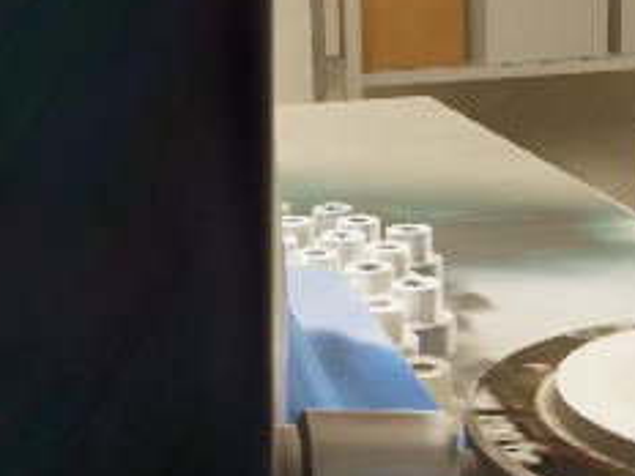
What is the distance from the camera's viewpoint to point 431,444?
17.9 cm

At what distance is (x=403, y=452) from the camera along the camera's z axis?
0.178 m

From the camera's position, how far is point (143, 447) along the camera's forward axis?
0.138 metres

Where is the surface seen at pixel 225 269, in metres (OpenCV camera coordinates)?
(-0.009, 0.003, 0.136)

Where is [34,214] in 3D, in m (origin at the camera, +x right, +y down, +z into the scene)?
(-0.026, -0.002, 0.133)

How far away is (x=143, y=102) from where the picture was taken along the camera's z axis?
0.132 meters

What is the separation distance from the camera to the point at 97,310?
135mm

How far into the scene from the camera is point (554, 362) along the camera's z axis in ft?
0.691

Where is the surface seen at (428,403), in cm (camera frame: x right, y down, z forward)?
(2.2, 3.3, 29.2)

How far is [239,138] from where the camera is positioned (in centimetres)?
13.5

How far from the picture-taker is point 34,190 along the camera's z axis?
5.22 inches

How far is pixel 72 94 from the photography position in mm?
131
